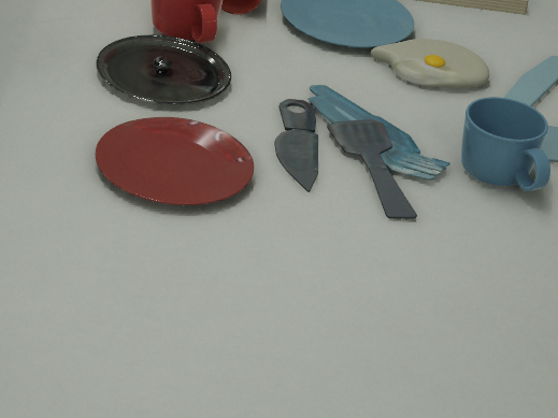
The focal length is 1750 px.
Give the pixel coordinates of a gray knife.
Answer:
[299, 152]

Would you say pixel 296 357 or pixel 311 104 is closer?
pixel 296 357

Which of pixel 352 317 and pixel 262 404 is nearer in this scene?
pixel 262 404

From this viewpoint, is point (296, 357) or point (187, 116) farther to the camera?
point (187, 116)

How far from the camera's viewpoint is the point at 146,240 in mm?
1087

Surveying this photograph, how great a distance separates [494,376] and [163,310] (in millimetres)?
198

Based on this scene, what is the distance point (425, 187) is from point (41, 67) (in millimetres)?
288

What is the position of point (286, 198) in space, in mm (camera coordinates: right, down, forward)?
(5, -7, 1148)

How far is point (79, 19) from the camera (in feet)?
4.30

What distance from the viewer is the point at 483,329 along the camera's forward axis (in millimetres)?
1060

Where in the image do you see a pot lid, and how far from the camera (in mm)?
(120, 66), 1256 mm

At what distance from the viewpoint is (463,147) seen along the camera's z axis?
3.931ft

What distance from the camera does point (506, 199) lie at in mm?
1185

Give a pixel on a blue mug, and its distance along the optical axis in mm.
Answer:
[490, 156], 1179 mm

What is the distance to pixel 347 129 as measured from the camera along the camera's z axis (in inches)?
48.01

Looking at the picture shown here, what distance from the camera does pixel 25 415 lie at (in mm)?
938

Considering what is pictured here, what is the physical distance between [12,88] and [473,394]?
16.14 inches

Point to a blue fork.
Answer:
[401, 160]

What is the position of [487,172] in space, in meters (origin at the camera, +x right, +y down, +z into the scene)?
(0.142, -0.025, 1.188)

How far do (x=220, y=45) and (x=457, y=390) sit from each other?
1.324 ft

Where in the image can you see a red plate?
[185,171]

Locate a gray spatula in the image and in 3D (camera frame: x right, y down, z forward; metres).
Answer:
[354,133], at (0.052, -0.052, 1.216)

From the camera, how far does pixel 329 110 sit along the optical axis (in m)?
1.24
